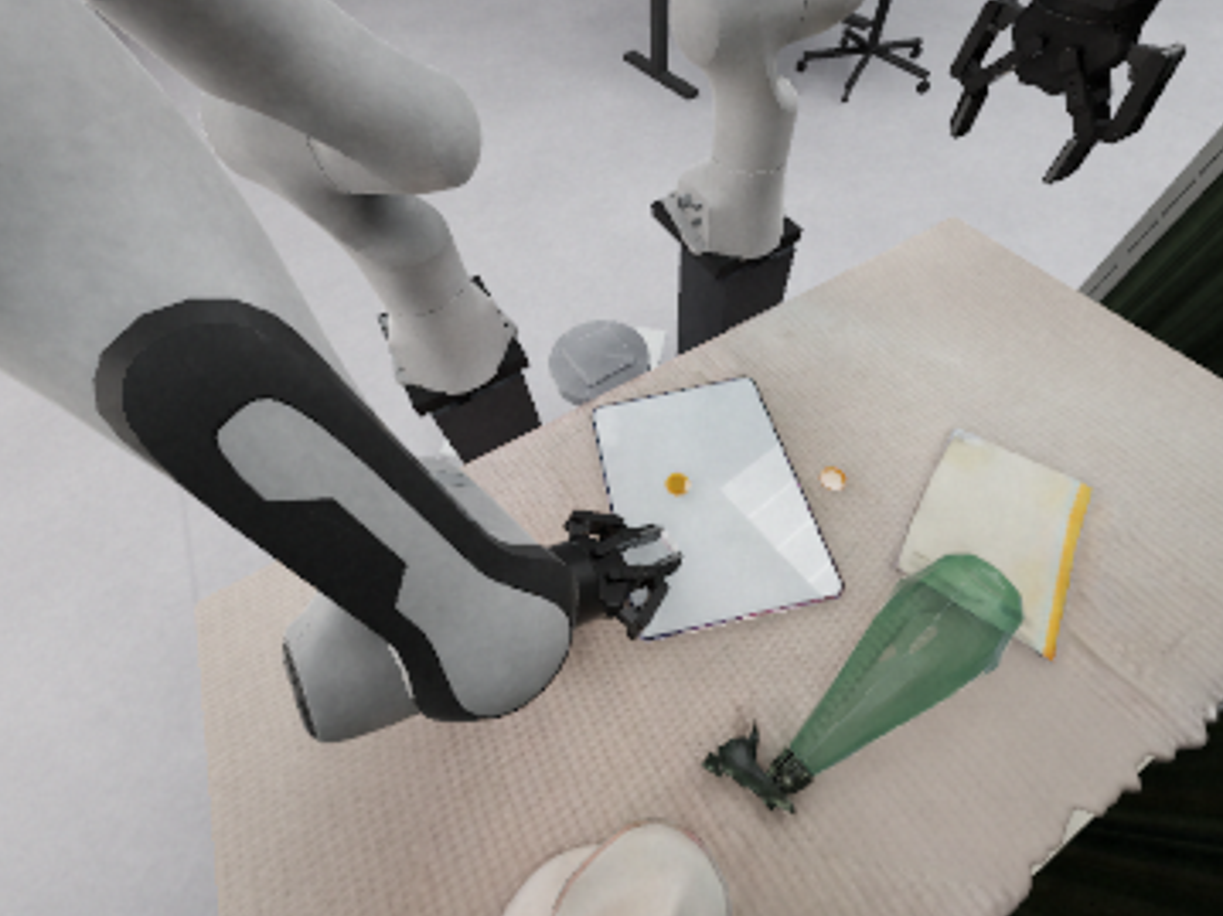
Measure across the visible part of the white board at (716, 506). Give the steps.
True size ≈ 29.5 cm
Edge pixels: (688, 388), (744, 618)
Size in pixels = √((744 − 688)² + (618 − 388)²) = 237 px
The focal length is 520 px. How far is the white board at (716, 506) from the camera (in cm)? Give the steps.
Depth = focal length × true size / size in pixels = 520 × 29.5 / 237 = 64.7 cm
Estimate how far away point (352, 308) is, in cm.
190.8
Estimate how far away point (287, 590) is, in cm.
59.8
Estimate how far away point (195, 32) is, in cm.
31.8
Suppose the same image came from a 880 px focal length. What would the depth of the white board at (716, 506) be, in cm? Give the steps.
Depth = focal length × true size / size in pixels = 880 × 29.5 / 237 = 109.5 cm
